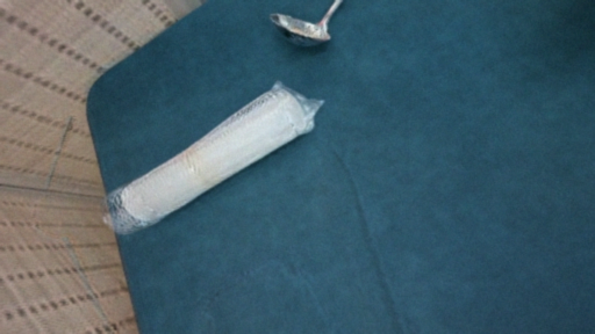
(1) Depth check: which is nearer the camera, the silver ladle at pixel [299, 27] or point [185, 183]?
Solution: Point [185, 183].
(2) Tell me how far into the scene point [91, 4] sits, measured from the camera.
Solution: 334 millimetres.
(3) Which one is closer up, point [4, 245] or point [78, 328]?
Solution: Point [78, 328].
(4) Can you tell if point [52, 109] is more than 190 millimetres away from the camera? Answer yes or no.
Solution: Yes.
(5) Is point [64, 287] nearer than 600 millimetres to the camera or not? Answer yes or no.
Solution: Yes.
